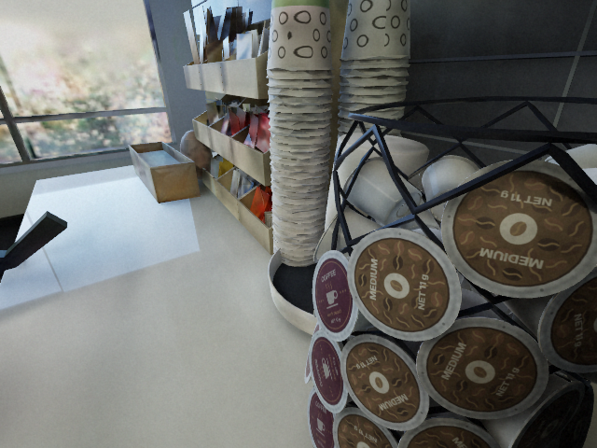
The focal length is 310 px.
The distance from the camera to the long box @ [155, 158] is 95.1 cm.
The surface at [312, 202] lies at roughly 44.4 cm from the camera.
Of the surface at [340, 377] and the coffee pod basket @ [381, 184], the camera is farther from the coffee pod basket @ [381, 184].
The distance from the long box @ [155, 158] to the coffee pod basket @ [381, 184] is 89.8 cm.
